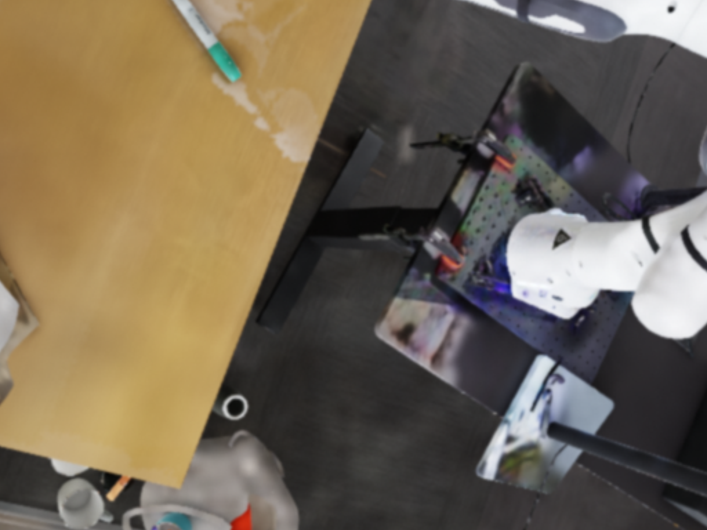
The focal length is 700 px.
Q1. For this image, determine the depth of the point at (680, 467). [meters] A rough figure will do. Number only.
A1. 1.1

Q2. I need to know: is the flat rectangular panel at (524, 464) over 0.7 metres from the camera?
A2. yes

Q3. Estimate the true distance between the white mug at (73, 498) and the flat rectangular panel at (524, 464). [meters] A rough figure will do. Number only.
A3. 1.1

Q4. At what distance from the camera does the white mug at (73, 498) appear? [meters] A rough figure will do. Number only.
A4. 1.7

